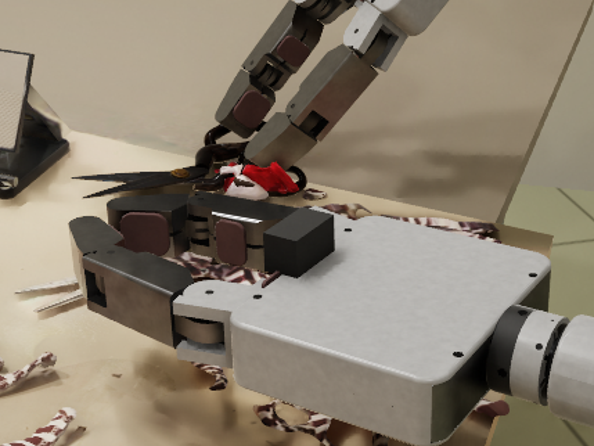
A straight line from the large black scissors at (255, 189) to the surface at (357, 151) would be 14.9 cm long.
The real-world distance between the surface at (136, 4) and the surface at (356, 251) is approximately 84.2 cm.
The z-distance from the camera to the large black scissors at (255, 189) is 96.9 cm.
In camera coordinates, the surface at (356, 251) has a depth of 66.3 cm.
